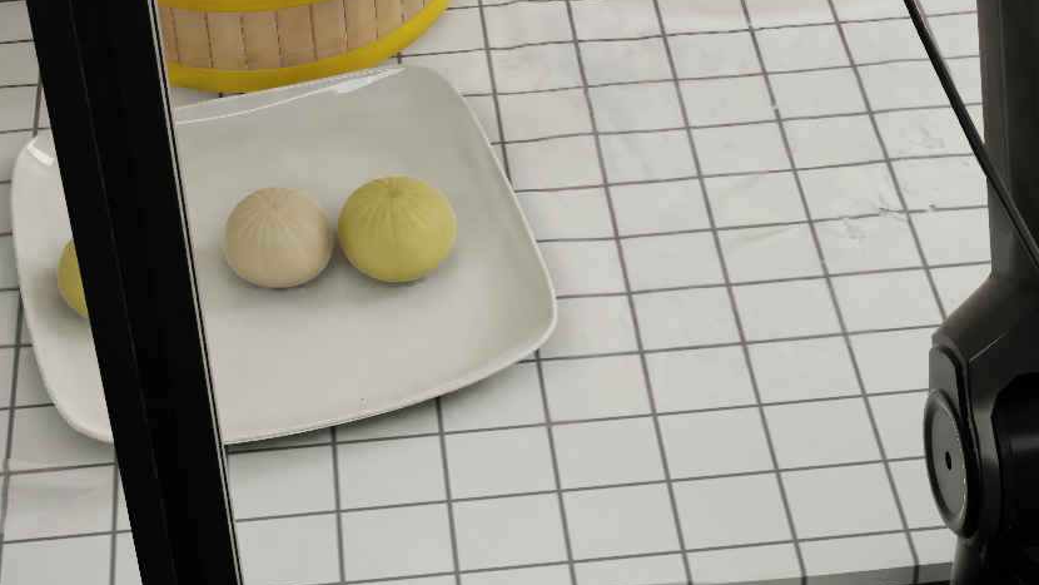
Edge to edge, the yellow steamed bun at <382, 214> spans 5.6 cm.
